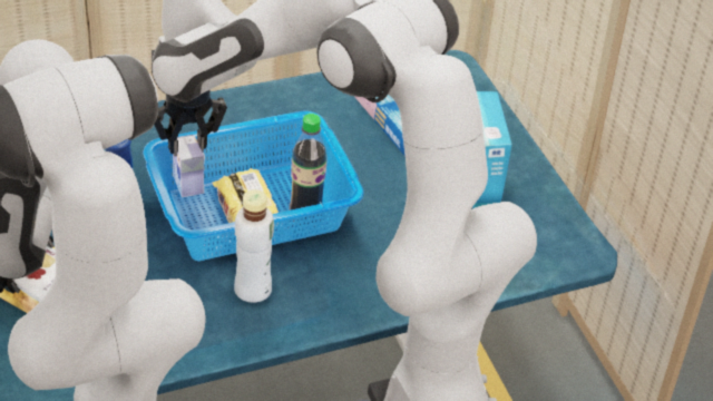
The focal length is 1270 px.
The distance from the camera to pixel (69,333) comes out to 1.57 m.
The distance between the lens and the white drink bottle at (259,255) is 2.11 m.
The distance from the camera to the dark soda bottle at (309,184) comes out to 2.25 m.
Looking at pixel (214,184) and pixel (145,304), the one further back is pixel (214,184).
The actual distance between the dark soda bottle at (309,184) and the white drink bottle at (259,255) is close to 0.20 m.
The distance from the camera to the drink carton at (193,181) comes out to 2.26 m.
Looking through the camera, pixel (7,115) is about 1.42 m away.
